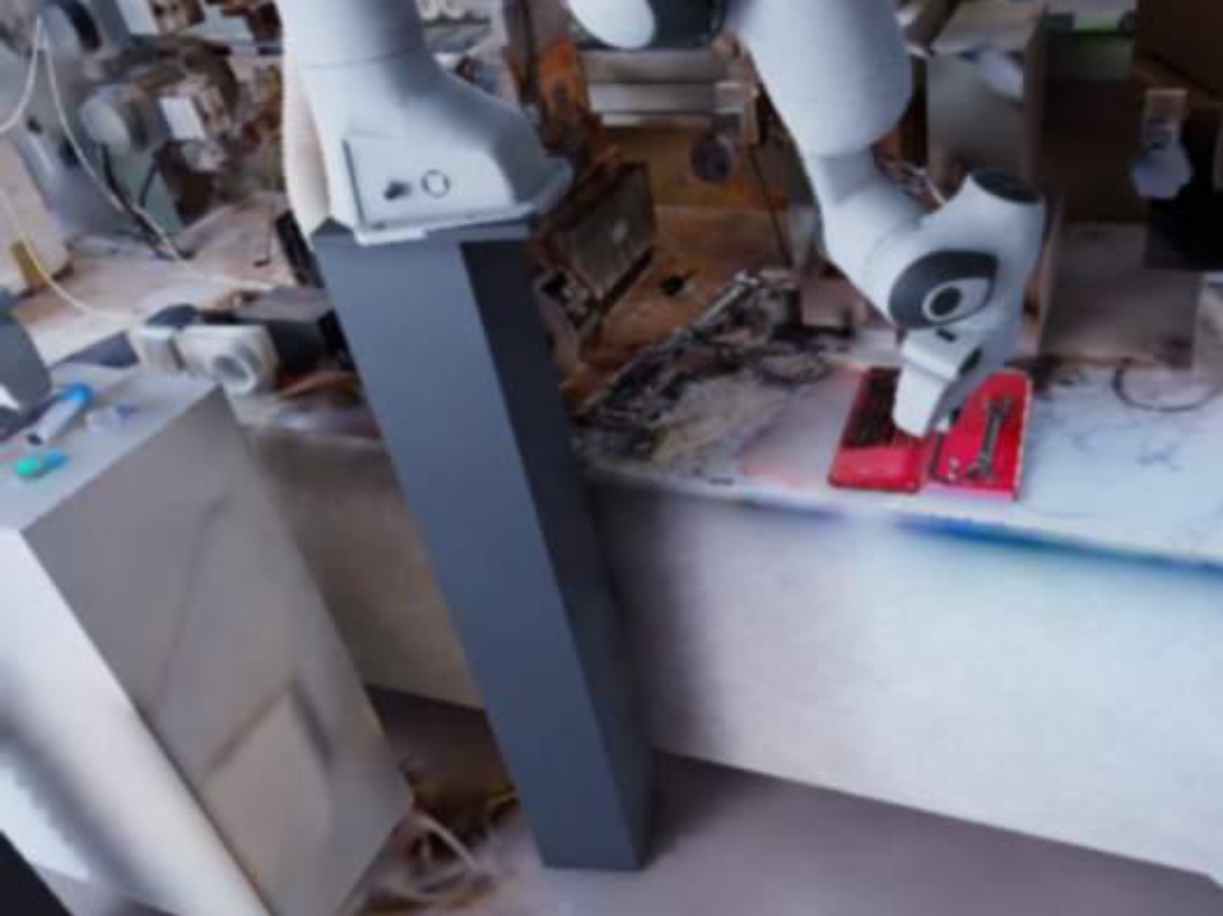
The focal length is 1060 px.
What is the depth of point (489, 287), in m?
0.999
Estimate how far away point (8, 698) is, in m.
1.215
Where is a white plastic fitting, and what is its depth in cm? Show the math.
Pixel: (180, 347)
Edges: (133, 329), (281, 365)
Size in the image = sqrt((281 - 133)^2 + (365 - 329)^2) = 152 px
Real size: about 22.1 cm
Depth = focal length * real size / size in the image = 1060 * 22.1 / 152 = 154.1 cm
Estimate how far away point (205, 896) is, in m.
1.366
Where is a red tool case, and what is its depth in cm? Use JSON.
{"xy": [898, 475], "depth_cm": 117.7}
